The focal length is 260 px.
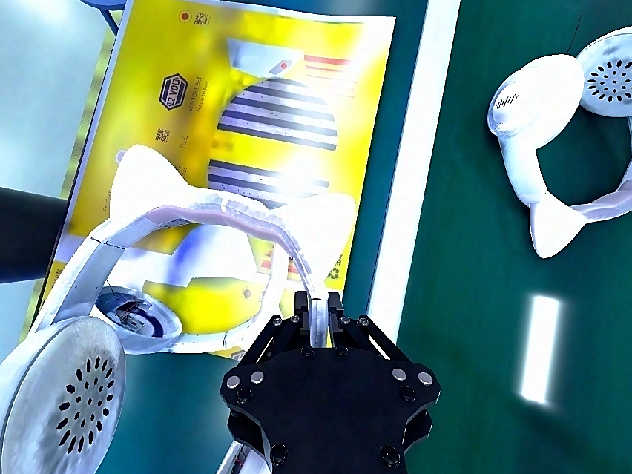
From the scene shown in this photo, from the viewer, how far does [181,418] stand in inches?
12.19

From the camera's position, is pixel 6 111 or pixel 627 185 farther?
pixel 6 111

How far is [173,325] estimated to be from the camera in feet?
0.962

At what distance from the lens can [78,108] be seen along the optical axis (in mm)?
997

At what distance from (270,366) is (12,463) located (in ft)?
0.396

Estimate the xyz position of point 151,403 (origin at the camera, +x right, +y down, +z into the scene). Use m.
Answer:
(-0.199, 0.197, 0.307)

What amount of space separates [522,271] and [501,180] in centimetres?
11.5

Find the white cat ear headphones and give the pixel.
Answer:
[72,351]

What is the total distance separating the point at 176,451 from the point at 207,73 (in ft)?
1.532

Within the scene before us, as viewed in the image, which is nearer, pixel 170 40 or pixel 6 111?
pixel 170 40

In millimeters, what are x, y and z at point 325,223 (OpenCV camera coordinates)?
(5, -10, 176)

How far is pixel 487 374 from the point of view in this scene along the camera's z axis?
0.342 m

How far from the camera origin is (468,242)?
1.133 ft

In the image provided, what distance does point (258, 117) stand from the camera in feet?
1.060

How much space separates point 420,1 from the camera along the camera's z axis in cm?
34.6

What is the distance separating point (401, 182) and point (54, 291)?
0.340m

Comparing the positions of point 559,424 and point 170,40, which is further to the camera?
point 559,424

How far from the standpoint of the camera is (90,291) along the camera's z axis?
0.168m
